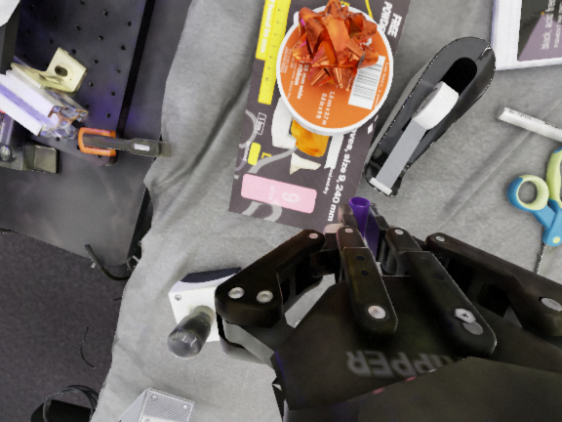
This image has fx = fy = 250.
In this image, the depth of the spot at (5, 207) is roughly 37.7 cm.
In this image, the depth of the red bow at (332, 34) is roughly 17.1 cm.
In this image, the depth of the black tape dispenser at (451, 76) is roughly 24.5 cm.
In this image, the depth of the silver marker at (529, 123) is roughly 25.0 cm.
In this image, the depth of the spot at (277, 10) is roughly 22.6 cm.
